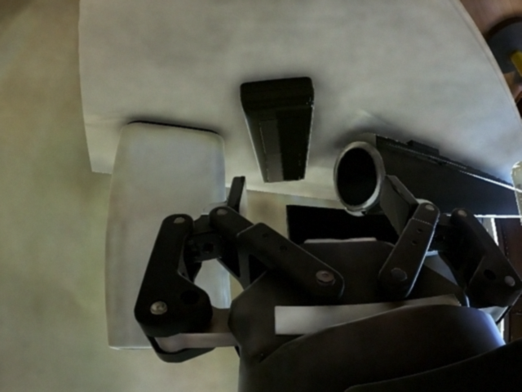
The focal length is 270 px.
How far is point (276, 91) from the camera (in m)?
0.178
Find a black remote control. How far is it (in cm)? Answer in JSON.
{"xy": [295, 99], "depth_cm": 17.6}
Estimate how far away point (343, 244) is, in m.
0.099
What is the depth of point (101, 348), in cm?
27.2
